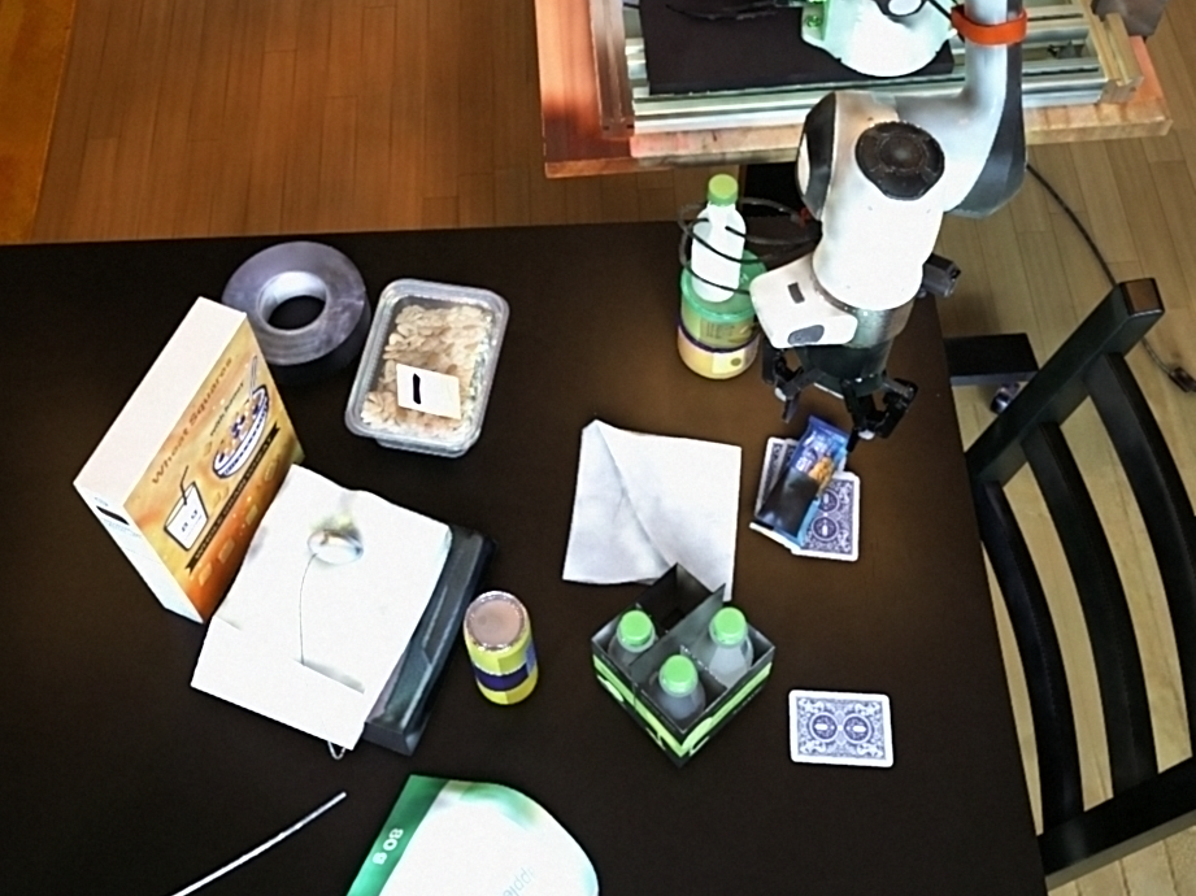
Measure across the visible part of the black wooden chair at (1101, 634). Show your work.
Real size ≈ 42.1 cm
Opposite edges: (1059, 347), (1134, 852)
Apparent size = √((1134 − 1059)² + (852 − 347)²) = 511 px
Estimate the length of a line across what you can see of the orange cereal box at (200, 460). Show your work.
Real size ≈ 21.2 cm
Opposite edges: (132, 563), (266, 363)
Apparent size = √((266 − 132)² + (563 − 363)²) = 241 px
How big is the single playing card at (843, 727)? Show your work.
Real size ≈ 8.8 cm
Opposite edges: (790, 725), (889, 730)
Apparent size = √((889 − 790)² + (730 − 725)²) = 99 px
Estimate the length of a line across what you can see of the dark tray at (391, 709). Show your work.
Real size ≈ 21.3 cm
Opposite edges: (389, 747), (458, 526)
Apparent size = √((458 − 389)² + (747 − 526)²) = 232 px
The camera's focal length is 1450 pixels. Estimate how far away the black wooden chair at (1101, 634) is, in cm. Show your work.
Distance from the camera = focal length × real size / apparent size = 1450 × 42.1 / 511 = 119.5 cm
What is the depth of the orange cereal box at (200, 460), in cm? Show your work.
Distance from the camera = focal length × real size / apparent size = 1450 × 21.2 / 241 = 127.6 cm
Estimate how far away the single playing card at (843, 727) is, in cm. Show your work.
Distance from the camera = focal length × real size / apparent size = 1450 × 8.8 / 99 = 128.9 cm
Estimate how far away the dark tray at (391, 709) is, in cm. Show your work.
Distance from the camera = focal length × real size / apparent size = 1450 × 21.3 / 232 = 133.1 cm
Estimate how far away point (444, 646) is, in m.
1.346
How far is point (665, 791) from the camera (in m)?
1.291
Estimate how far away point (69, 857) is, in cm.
128.8
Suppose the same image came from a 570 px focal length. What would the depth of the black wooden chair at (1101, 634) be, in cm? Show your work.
Distance from the camera = focal length × real size / apparent size = 570 × 42.1 / 511 = 47.0 cm
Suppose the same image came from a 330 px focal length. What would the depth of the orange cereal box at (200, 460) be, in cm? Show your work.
Distance from the camera = focal length × real size / apparent size = 330 × 21.2 / 241 = 29.0 cm
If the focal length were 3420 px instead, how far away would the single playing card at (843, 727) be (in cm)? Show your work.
Distance from the camera = focal length × real size / apparent size = 3420 × 8.8 / 99 = 304.0 cm
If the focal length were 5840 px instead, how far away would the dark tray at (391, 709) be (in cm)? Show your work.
Distance from the camera = focal length × real size / apparent size = 5840 × 21.3 / 232 = 536.2 cm
